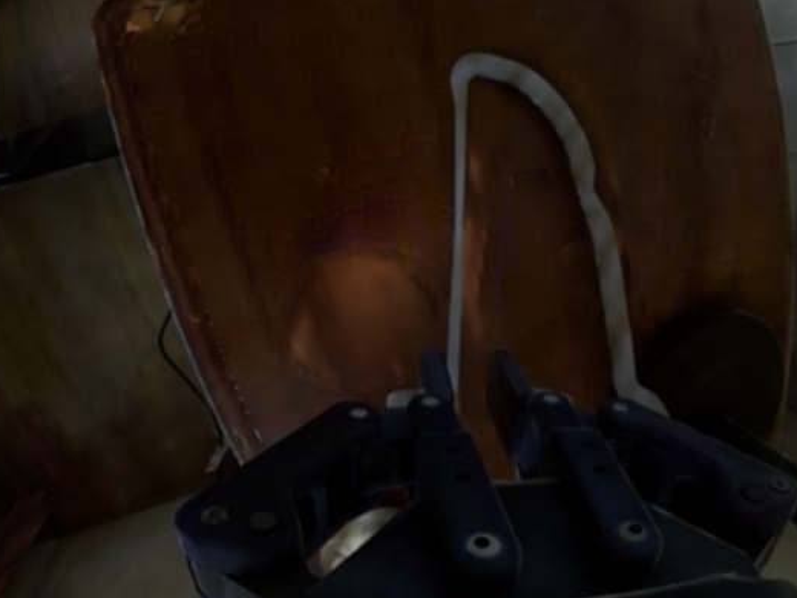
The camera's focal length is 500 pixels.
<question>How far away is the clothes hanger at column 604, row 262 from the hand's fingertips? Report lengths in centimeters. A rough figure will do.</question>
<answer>About 10 centimeters.</answer>
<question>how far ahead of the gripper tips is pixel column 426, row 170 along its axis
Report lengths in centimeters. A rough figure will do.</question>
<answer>About 6 centimeters.</answer>
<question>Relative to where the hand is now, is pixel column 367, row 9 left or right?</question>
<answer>Left.</answer>
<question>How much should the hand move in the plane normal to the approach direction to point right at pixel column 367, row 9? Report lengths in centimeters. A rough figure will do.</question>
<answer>3 centimeters left, then 14 centimeters up.</answer>
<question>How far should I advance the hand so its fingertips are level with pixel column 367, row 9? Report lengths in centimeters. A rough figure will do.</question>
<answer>About 6 centimeters.</answer>
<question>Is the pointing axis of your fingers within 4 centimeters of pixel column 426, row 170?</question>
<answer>Nope.</answer>
